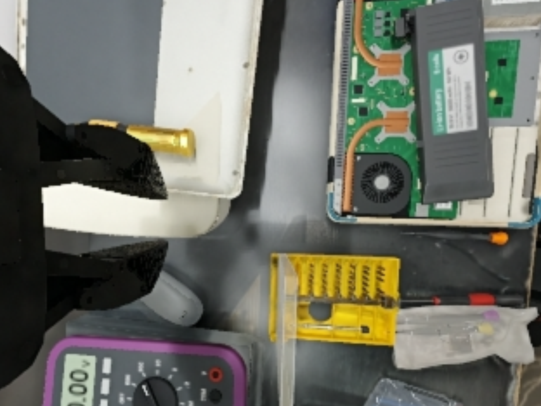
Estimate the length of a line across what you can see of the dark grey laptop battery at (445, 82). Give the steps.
Physical size ≈ 21.1 cm
Endpoints: (437, 2), (458, 200)
Size in pixels = sqrt((458 - 437)^2 + (200 - 2)^2) = 199 px
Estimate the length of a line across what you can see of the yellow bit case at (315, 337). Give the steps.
Physical size ≈ 15.8 cm
Endpoints: (270, 336), (395, 339)
Size in pixels = sqrt((395 - 270)^2 + (339 - 336)^2) = 125 px
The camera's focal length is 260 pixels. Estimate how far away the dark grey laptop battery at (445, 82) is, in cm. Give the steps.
Distance from the camera = focal length * physical size / size in pixels = 260 * 21.1 / 199 = 27.6 cm
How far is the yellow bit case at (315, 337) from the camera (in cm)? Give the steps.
Distance from the camera = focal length * physical size / size in pixels = 260 * 15.8 / 125 = 32.9 cm
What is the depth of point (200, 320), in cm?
36.8
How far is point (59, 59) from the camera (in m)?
0.24
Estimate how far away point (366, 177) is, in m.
0.31
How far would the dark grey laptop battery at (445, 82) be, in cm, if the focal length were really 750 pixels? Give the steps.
Distance from the camera = focal length * physical size / size in pixels = 750 * 21.1 / 199 = 79.5 cm
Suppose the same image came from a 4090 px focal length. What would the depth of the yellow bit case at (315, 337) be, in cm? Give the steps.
Distance from the camera = focal length * physical size / size in pixels = 4090 * 15.8 / 125 = 517.0 cm
